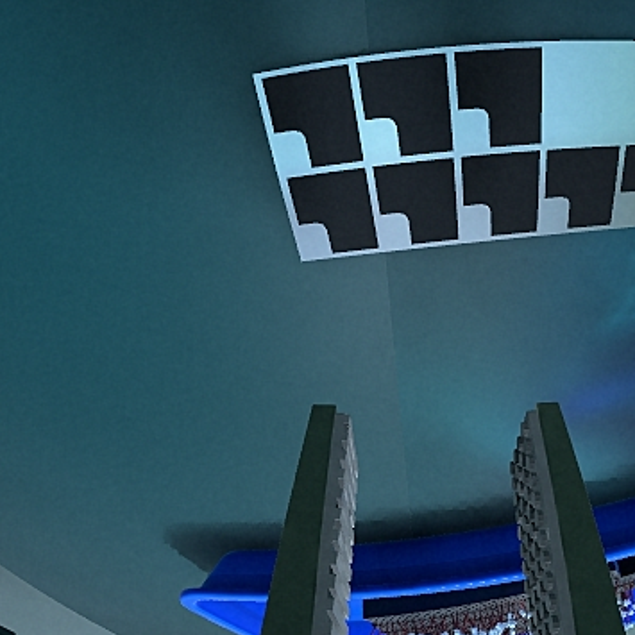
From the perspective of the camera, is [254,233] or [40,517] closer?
[254,233]

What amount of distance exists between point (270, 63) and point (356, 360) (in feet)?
0.369

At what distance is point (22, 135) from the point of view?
0.464 ft

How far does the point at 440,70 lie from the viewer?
0.378 feet

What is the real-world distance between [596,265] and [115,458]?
25.6 cm

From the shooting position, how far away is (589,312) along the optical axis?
16.8 cm

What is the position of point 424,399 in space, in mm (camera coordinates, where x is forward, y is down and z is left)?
(208, 34, -44)

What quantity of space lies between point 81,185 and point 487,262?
0.134 m

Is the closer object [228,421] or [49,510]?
[228,421]

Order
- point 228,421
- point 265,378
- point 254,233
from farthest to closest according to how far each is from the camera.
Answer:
point 228,421 > point 265,378 > point 254,233

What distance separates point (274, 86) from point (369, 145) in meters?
0.030

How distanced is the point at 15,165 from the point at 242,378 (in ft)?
0.389

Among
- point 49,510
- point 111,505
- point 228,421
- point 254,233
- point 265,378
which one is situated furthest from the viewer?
point 49,510

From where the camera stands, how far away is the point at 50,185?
0.504ft

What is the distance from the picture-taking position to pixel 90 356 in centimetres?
21.1

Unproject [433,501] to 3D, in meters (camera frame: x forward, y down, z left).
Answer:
(0.272, 0.104, -0.062)

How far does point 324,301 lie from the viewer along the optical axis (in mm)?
176

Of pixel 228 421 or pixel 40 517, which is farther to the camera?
pixel 40 517

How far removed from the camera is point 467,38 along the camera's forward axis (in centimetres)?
11.1

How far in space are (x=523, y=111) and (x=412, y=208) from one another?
0.042m

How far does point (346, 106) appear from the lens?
125 mm

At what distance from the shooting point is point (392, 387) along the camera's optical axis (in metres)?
0.204

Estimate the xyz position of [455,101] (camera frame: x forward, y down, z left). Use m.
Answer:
(0.122, -0.056, -0.034)
